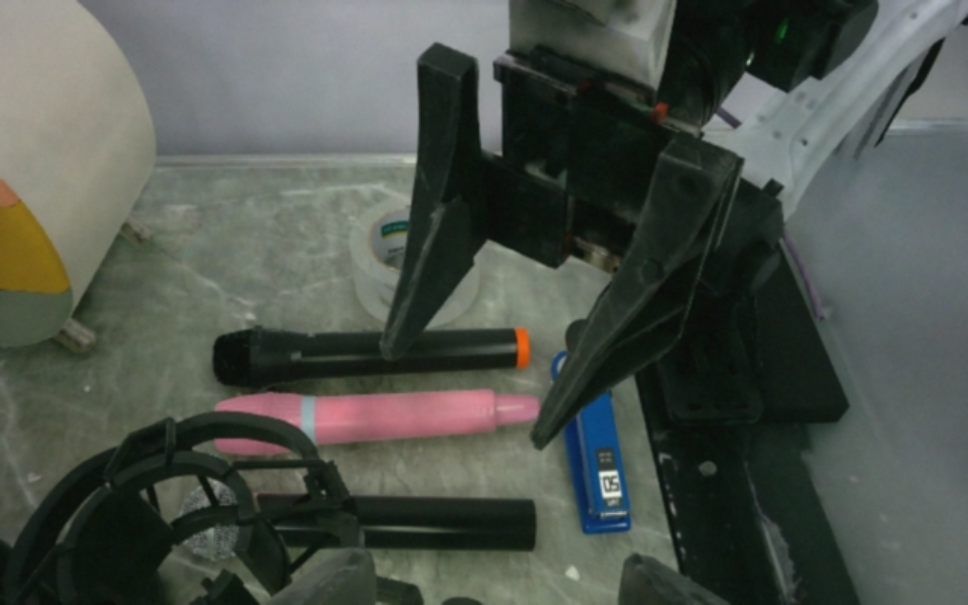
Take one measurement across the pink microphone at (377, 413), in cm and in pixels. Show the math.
Real size: about 3.3 cm
Edge pixels: (377, 394), (377, 440)
Apparent size = 440 - 394 = 46 px
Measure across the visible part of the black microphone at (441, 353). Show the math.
Real size: about 18.3 cm
Edge pixels: (290, 357), (529, 351)
Apparent size = sqrt((529 - 290)^2 + (357 - 351)^2) = 239 px
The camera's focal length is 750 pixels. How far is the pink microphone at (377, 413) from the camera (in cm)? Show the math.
Distance = focal length * real size / apparent size = 750 * 3.3 / 46 = 53.8 cm
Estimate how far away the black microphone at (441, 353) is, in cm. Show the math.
Distance = focal length * real size / apparent size = 750 * 18.3 / 239 = 57.4 cm
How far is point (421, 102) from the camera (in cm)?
28.2
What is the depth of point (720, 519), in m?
0.531
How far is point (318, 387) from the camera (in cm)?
59.2
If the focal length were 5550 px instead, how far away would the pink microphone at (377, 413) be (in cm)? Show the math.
Distance = focal length * real size / apparent size = 5550 * 3.3 / 46 = 398.2 cm
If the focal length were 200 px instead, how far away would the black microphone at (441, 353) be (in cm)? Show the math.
Distance = focal length * real size / apparent size = 200 * 18.3 / 239 = 15.3 cm
